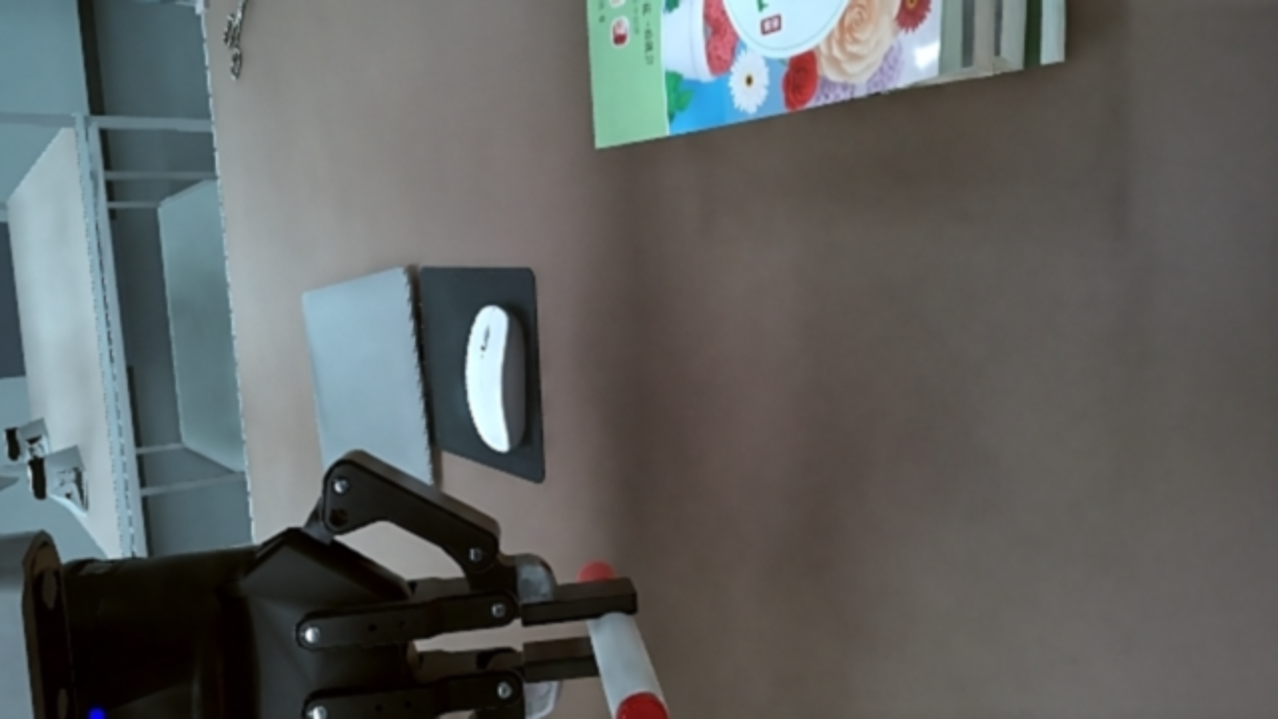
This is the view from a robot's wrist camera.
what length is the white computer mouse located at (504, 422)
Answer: 4.4 inches
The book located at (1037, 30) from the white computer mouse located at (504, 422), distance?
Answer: 18.8 inches
